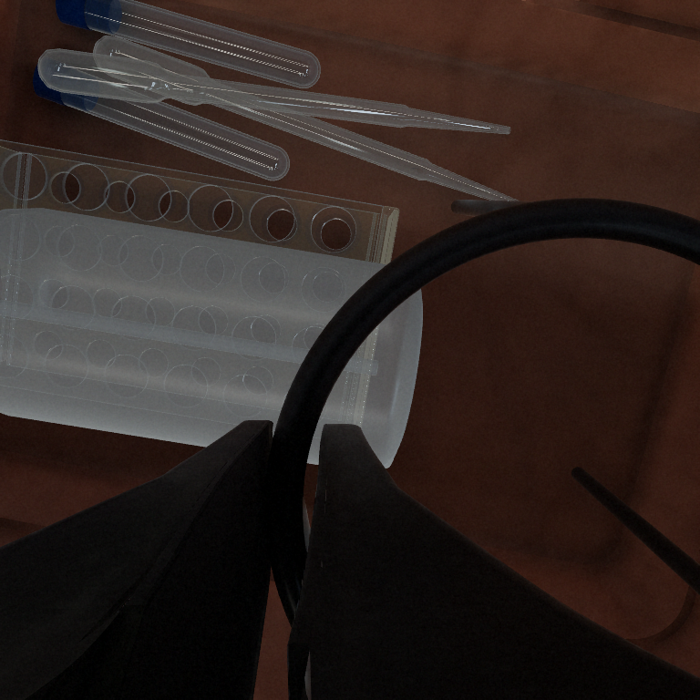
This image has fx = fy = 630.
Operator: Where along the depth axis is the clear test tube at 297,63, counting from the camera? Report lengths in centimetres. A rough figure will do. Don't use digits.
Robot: Twenty centimetres.
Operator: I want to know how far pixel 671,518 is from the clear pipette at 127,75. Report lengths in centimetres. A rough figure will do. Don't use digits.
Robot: Twenty-two centimetres.
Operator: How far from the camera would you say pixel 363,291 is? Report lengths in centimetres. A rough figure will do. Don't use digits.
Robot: Eight centimetres.
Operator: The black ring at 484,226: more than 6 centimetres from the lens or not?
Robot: Yes.
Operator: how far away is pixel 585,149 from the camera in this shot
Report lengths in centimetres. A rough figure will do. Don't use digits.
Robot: Twenty-two centimetres.
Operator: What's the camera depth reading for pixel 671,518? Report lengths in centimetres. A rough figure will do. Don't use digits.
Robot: Twenty-one centimetres.
